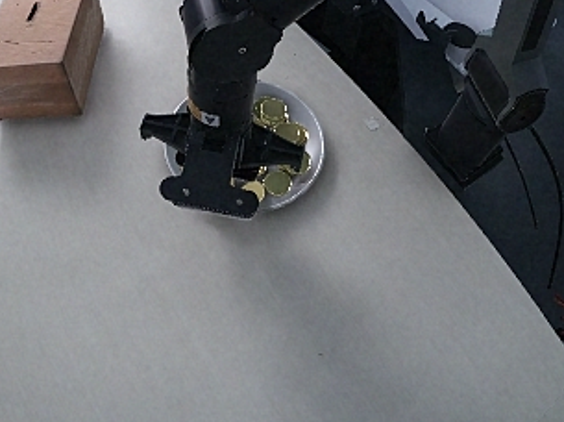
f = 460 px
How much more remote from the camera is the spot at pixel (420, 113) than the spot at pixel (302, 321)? ~117 mm
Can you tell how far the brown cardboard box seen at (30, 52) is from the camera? ~480 mm
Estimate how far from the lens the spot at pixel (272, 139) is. ~450 mm
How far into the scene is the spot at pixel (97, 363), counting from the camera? ~437 mm
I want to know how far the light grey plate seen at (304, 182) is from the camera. ~551 mm
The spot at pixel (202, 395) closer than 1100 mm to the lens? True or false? True
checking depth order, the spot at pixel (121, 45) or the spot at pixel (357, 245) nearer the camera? The spot at pixel (357, 245)
